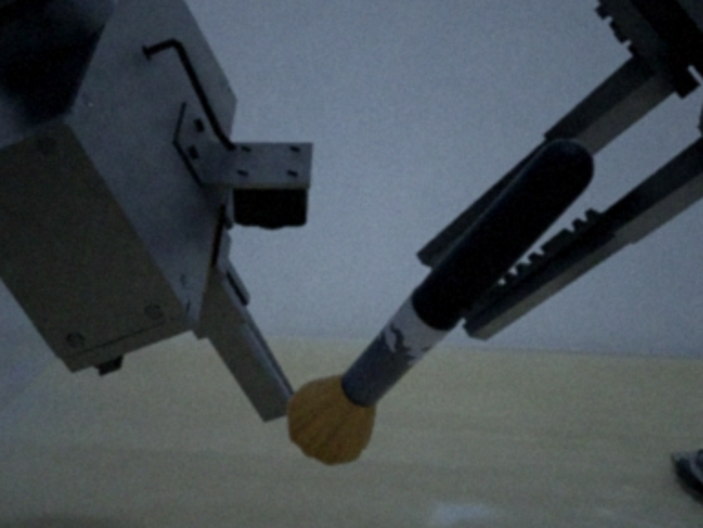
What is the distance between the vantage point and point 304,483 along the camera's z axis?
23.00 inches

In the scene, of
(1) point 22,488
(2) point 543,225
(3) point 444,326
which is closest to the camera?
(2) point 543,225

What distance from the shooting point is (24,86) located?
0.39 m

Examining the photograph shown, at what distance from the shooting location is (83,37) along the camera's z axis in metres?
0.40

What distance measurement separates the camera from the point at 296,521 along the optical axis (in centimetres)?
54.9

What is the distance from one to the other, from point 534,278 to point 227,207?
156 millimetres

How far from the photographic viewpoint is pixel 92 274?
37.5 cm

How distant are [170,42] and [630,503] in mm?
284

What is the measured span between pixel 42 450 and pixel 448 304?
33.5 centimetres

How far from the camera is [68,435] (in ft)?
2.08

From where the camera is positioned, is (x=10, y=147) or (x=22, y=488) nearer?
(x=10, y=147)

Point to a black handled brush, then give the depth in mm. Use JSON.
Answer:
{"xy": [338, 408], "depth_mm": 380}

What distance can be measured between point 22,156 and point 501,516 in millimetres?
283

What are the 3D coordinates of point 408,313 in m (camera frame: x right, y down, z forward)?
(0.015, 0.013, 0.347)

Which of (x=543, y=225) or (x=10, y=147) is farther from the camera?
(x=10, y=147)

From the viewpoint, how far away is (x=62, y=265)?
0.37m

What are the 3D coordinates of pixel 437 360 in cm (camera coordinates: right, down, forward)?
(4.7, 5.3, 73.3)

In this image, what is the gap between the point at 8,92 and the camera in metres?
0.39
